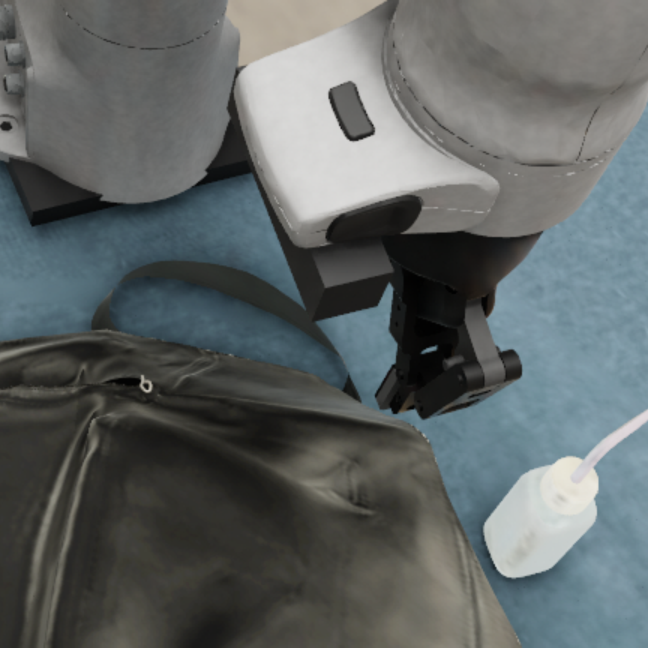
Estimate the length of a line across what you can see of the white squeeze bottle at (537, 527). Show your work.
Actual span ≈ 5.1 cm
Edge pixels: (504, 499), (565, 551)
Apparent span = √((565 - 504)² + (551 - 499)²) = 80 px
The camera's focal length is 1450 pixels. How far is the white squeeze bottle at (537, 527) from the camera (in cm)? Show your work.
Depth = focal length × actual span / apparent span = 1450 × 5.1 / 80 = 92.4 cm
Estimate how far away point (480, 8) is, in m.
0.41
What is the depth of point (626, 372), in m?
1.03
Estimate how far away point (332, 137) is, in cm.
46.6
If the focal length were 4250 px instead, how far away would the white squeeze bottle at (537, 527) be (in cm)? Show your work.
Depth = focal length × actual span / apparent span = 4250 × 5.1 / 80 = 270.9 cm
